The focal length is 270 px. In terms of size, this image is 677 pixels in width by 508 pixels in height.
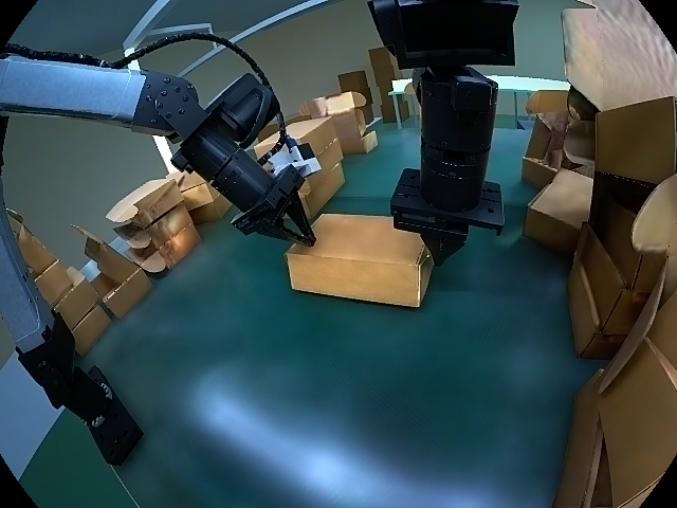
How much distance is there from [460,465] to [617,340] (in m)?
0.20

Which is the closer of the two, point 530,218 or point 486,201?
point 486,201

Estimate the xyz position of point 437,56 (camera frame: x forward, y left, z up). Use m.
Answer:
(0.130, -0.062, 0.123)

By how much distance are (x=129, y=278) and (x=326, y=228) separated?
420mm

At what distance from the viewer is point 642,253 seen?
0.08m

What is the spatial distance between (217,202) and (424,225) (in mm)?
629

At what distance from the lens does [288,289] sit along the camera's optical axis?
0.40 meters

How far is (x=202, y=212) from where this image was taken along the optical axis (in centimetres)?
68.5

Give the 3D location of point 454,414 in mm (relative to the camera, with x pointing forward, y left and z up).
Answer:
(201, -105, -146)

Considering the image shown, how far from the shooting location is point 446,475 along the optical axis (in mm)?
157

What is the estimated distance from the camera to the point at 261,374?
28.4 centimetres

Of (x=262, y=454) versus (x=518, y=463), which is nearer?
(x=518, y=463)

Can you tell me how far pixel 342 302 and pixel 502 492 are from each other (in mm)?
288

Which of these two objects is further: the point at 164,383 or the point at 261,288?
the point at 261,288

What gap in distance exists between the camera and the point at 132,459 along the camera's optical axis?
0.19m

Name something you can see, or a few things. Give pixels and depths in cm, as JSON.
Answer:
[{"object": "brown box", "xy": [121, 297], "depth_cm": 42.1}]

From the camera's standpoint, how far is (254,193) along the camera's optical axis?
28.7 cm

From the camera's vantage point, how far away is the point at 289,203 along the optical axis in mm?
324
